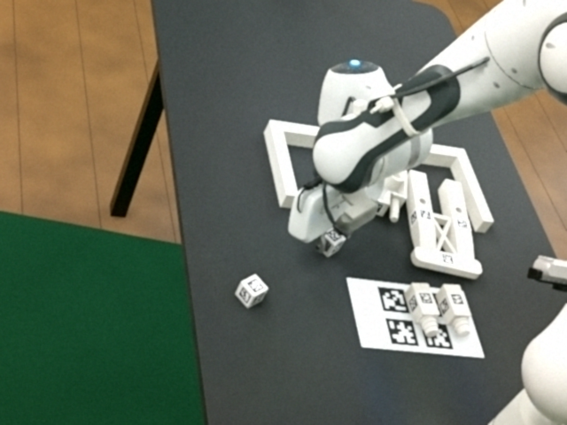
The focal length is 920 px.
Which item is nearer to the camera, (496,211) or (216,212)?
(216,212)

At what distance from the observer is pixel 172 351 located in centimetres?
212.1

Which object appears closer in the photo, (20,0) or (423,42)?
(423,42)

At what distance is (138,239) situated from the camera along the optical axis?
2.317m

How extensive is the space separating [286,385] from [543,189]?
6.658 feet

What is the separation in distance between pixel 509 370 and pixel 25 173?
1.391 m

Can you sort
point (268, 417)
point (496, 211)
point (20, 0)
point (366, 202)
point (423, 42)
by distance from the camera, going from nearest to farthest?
point (268, 417)
point (366, 202)
point (496, 211)
point (423, 42)
point (20, 0)

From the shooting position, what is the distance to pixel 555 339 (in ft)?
3.062

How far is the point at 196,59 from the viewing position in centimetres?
167.3

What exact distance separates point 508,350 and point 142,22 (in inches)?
72.73

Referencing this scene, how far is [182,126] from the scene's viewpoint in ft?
5.058

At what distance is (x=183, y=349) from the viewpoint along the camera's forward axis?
213.8cm

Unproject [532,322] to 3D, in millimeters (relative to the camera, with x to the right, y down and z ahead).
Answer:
(414, 183, 1525)

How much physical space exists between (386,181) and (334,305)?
0.309 meters

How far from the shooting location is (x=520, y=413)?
107.0cm

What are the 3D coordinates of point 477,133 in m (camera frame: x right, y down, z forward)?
(0.388, -0.158, 1.834)

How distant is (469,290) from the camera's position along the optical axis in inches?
59.94
